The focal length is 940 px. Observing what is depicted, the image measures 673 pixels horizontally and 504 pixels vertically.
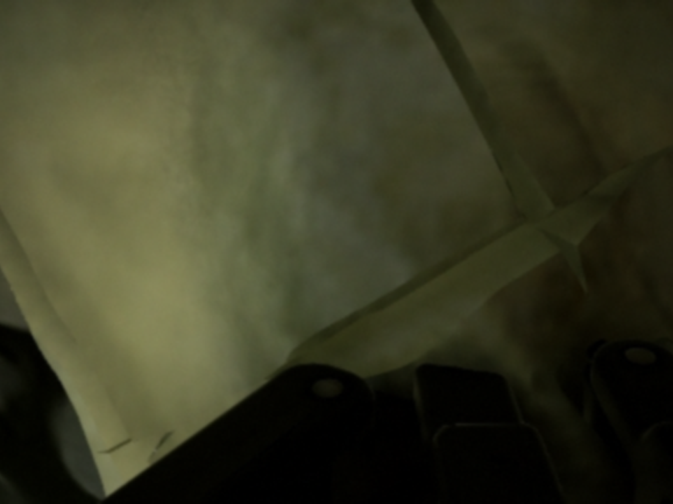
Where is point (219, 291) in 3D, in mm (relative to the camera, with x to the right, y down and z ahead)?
(-20, 7, 164)

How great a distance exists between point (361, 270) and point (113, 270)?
0.196 ft

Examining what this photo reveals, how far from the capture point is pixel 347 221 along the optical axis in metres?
0.13

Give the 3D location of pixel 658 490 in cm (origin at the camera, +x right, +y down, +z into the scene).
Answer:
(3.5, 2.6, 10.3)

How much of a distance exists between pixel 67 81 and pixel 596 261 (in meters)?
0.10

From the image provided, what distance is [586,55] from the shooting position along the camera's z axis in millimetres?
140

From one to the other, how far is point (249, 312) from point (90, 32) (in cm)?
5.7

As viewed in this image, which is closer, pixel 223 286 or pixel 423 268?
pixel 423 268

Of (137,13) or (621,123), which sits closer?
(621,123)

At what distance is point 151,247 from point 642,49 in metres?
0.09

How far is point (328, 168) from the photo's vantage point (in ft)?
0.44

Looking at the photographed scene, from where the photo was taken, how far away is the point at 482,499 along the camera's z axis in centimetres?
9.2

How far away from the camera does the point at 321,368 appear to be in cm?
12.5

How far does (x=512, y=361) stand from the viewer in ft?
0.40

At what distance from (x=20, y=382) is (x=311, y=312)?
0.837 ft

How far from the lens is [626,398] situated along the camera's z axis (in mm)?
117

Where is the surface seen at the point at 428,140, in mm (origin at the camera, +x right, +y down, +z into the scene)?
(13, -16, 133)

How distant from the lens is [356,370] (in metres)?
0.14

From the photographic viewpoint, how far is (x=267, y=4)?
15.3 centimetres

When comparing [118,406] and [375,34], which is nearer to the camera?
[375,34]

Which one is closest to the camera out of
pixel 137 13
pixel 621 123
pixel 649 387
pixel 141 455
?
pixel 649 387

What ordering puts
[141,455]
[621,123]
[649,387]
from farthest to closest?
[141,455]
[621,123]
[649,387]
